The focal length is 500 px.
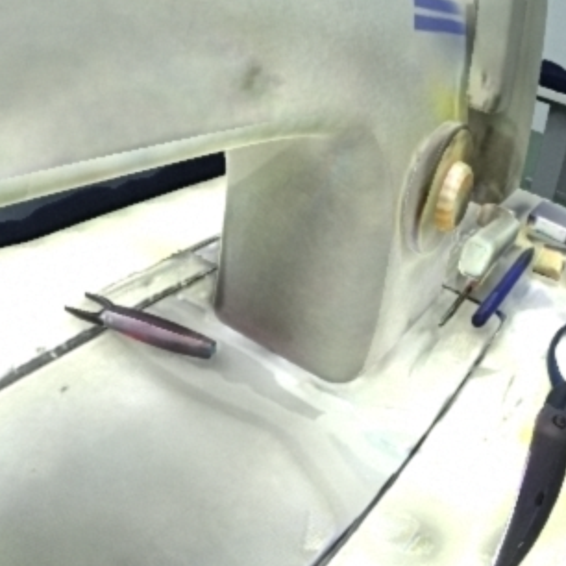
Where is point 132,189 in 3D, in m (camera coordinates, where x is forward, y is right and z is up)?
(0.424, -0.131, 0.084)

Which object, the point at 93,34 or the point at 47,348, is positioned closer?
the point at 93,34

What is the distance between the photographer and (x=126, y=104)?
9.7cm

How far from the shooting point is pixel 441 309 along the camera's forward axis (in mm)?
330

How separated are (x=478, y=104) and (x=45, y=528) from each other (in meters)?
0.29

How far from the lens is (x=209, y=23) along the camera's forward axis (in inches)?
4.13

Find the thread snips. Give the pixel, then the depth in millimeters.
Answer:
(161, 333), 268 millimeters

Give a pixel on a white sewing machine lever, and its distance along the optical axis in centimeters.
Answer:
(504, 237), 25.3 centimeters

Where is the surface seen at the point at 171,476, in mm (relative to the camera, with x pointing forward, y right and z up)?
(203, -48, -84)

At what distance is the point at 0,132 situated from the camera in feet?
0.25

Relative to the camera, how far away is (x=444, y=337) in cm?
30.4

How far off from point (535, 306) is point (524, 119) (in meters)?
0.14

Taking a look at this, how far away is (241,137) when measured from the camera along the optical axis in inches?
5.10

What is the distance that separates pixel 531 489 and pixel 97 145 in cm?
22.3

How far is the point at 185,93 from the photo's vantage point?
108mm

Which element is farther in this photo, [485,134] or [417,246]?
[485,134]

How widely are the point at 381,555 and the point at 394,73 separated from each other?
0.630 ft

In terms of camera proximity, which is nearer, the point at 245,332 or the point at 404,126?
the point at 404,126

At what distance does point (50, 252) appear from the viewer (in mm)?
358
